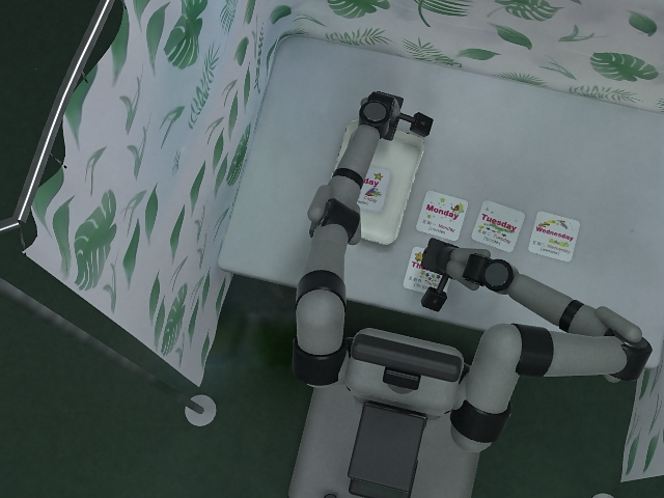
Let me check the distance from point (19, 300) to point (524, 412).
A: 1.14 m
B: 1.86 m

B

What's the depth to point (524, 412)?
A: 12.83 m
B: 2.99 m
C: 6.19 m
D: 26.56 m

B

What distance is point (367, 189) from the camera at?
A: 3.44 m
B: 4.94 m
C: 2.39 m
D: 1.66 m

C

